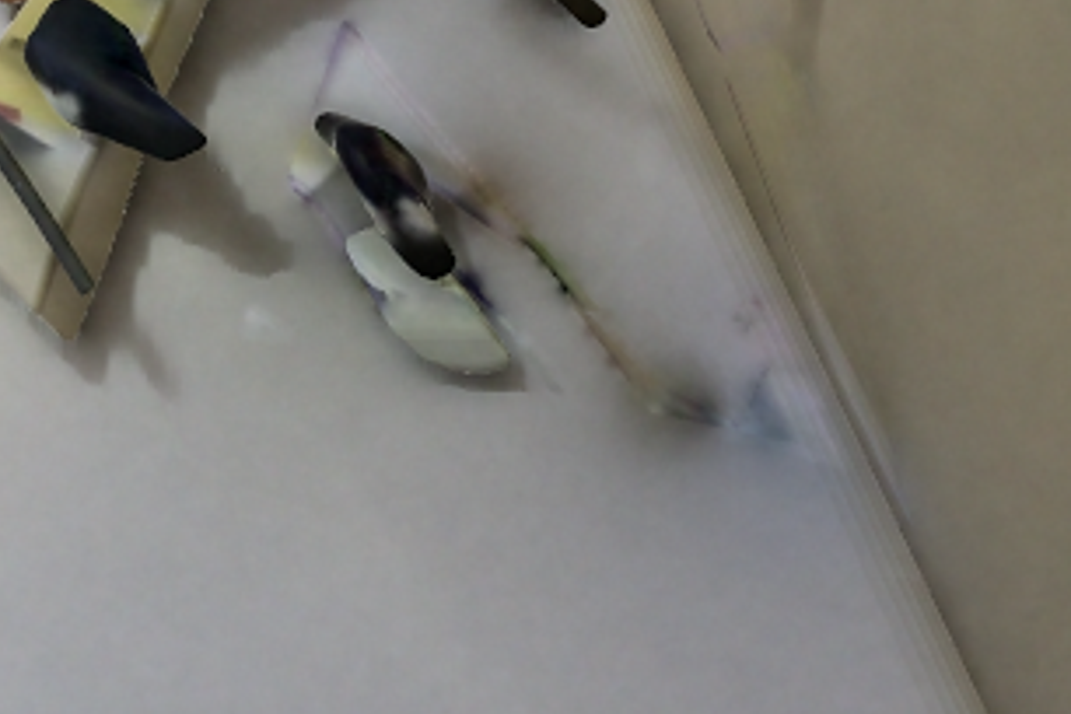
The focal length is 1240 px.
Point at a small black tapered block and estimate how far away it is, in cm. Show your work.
Location: (78, 71)
Opposite edges: (63, 118), (146, 61)
Size in the image = sqrt((146 - 63)^2 + (118 - 61)^2) = 101 px
True size: about 3.1 cm
Depth = focal length * true size / size in the image = 1240 * 3.1 / 101 = 38.1 cm
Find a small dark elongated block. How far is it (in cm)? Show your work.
Location: (407, 211)
Opposite edges: (347, 116), (448, 272)
Size in the image = sqrt((448 - 347)^2 + (272 - 116)^2) = 186 px
True size: about 6.0 cm
Depth = focal length * true size / size in the image = 1240 * 6.0 / 186 = 40.0 cm
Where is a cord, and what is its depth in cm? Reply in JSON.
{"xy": [40, 215], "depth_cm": 36.8}
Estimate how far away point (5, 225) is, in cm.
38.2
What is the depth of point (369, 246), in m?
0.388
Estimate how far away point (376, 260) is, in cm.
38.5
